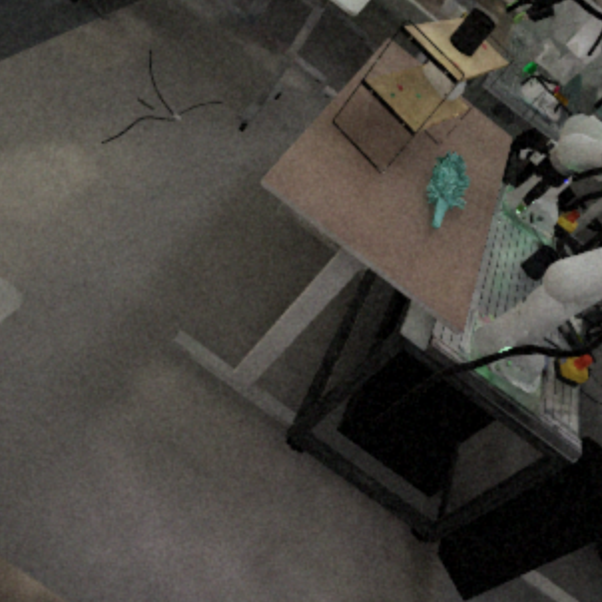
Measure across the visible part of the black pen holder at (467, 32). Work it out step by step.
True size ≈ 12.9 cm
Edge pixels: (457, 49), (487, 14)
Size in the image = √((487 - 457)² + (49 - 14)²) = 46 px
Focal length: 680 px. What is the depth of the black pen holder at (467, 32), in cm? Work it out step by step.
Distance = focal length · true size / size in the image = 680 · 12.9 / 46 = 190.7 cm
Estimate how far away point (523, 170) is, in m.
3.499
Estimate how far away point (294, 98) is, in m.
3.612
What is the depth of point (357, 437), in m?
2.205
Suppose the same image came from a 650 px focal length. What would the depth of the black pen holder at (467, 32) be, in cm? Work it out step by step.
Distance = focal length · true size / size in the image = 650 · 12.9 / 46 = 182.3 cm
